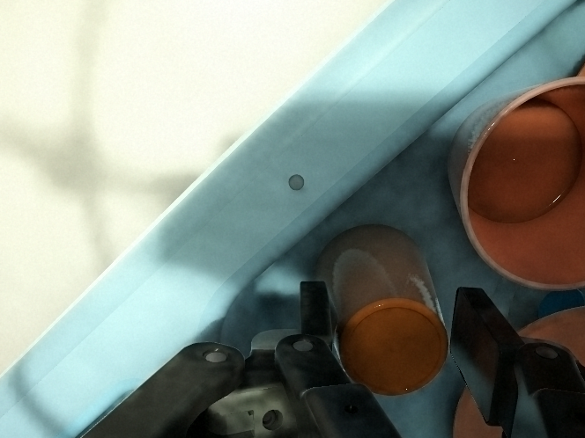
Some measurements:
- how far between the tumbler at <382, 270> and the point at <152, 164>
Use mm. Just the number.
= 114
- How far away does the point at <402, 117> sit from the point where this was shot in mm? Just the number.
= 136
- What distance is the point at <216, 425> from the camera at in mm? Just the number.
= 117
